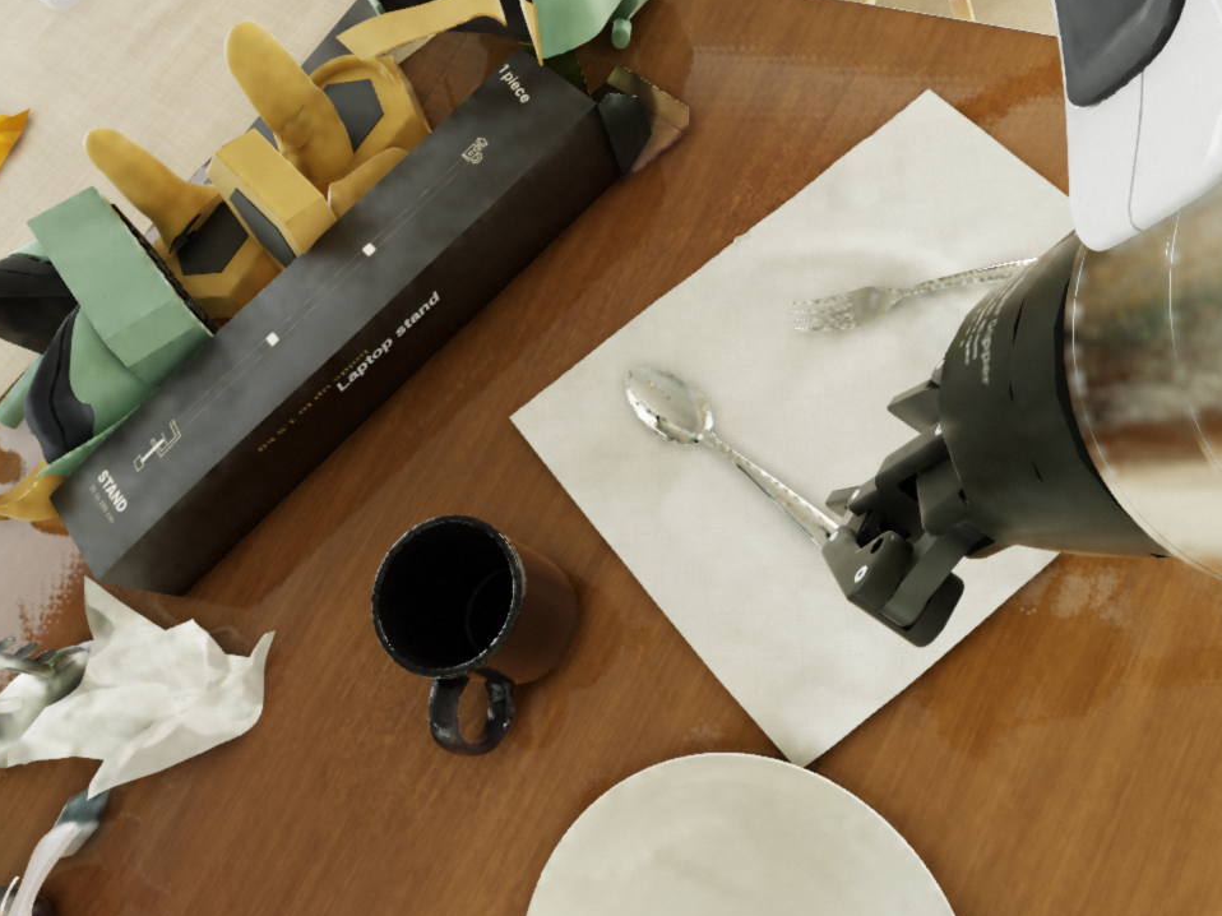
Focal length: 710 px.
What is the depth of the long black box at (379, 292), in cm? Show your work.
Physical span ≈ 50.6 cm
Endpoints: (86, 562), (626, 67)
Span in pixels = sqrt((626 - 86)^2 + (562 - 67)^2) = 733 px
Depth = focal length * physical span / span in pixels = 710 * 50.6 / 733 = 49.0 cm
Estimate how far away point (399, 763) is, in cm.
43.9
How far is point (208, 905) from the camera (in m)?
0.445
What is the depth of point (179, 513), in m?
0.454
